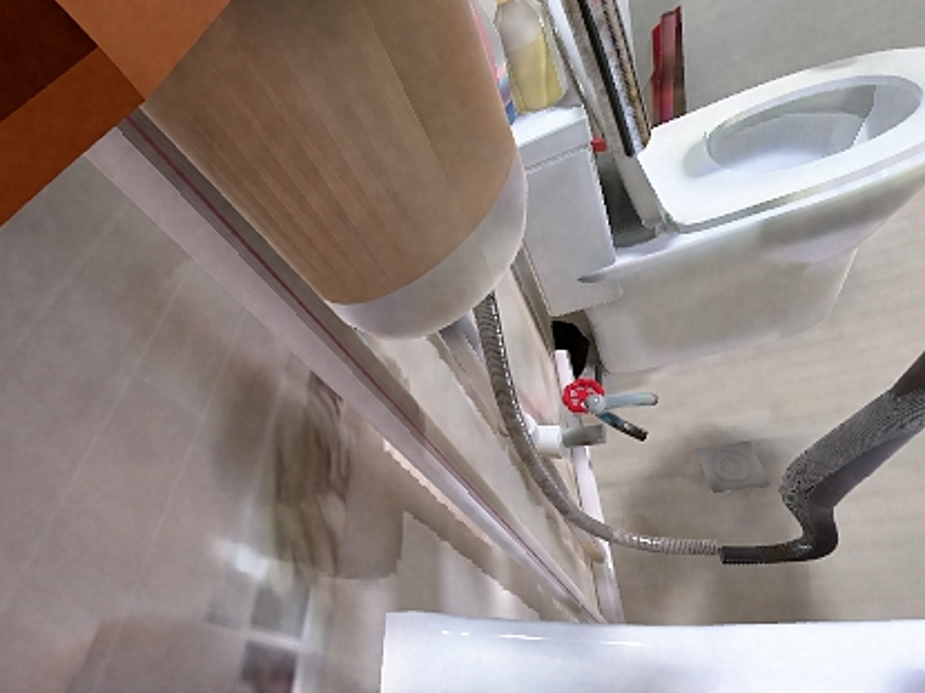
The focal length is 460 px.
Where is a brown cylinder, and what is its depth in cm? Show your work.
Position in the image: (426, 310)
Edges: (367, 331), (525, 200)
Size in the image = √((525 - 367)² + (331 - 200)²) = 205 px
Physical size ≈ 4.9 cm
Distance from the camera = focal length × physical size / size in the image = 460 × 4.9 / 205 = 11.0 cm
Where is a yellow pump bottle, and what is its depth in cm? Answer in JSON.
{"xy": [524, 12], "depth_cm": 64.5}
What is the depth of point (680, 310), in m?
1.001
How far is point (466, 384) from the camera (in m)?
0.436
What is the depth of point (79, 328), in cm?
12.5
